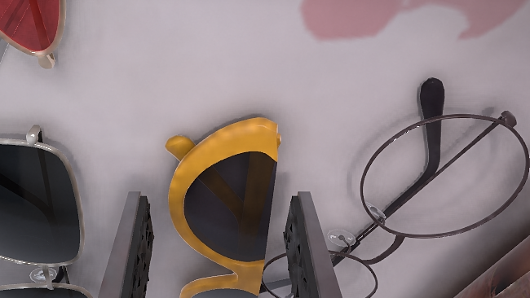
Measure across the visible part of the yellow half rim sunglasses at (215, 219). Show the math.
Physical size ≈ 3.7 cm
Edges: (170, 216), (268, 223)
Apparent size = √((268 - 170)² + (223 - 216)²) = 98 px
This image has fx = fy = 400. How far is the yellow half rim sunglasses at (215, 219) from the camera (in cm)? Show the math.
Depth = focal length × physical size / apparent size = 400 × 3.7 / 98 = 15.1 cm
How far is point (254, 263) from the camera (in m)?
0.16
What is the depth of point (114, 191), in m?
0.16
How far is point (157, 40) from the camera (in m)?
0.11
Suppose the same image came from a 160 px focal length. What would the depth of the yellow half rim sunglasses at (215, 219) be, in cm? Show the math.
Depth = focal length × physical size / apparent size = 160 × 3.7 / 98 = 6.0 cm
